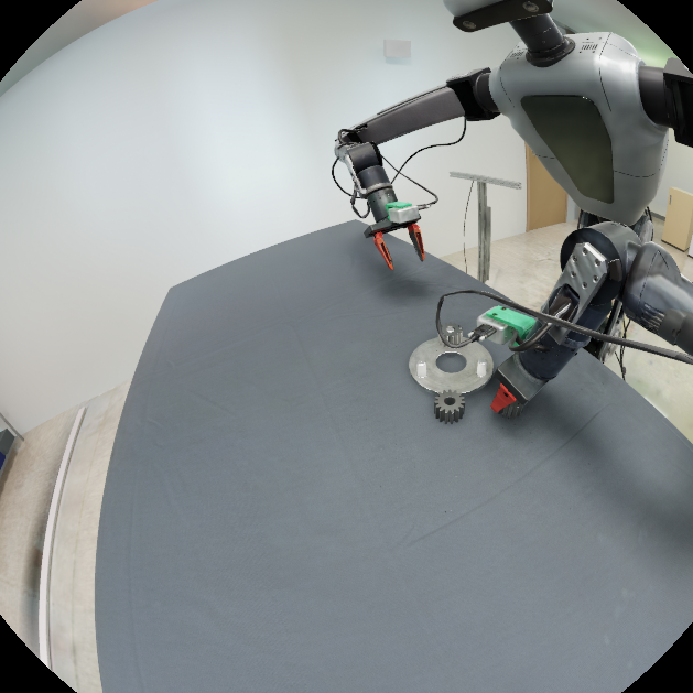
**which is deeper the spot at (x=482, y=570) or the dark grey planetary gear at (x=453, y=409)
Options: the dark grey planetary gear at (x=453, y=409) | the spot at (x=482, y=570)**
the dark grey planetary gear at (x=453, y=409)

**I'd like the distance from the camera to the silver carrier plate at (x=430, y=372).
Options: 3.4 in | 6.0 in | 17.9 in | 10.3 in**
17.9 in

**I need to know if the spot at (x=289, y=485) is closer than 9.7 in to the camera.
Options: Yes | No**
No

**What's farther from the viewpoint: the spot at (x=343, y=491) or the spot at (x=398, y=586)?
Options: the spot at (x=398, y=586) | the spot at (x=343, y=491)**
the spot at (x=343, y=491)

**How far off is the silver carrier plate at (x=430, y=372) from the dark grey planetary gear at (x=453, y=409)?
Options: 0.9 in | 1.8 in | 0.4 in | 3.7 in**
3.7 in

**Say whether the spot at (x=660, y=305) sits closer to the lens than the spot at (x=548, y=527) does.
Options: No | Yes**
Yes

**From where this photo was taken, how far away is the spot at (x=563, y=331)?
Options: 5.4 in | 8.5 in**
8.5 in

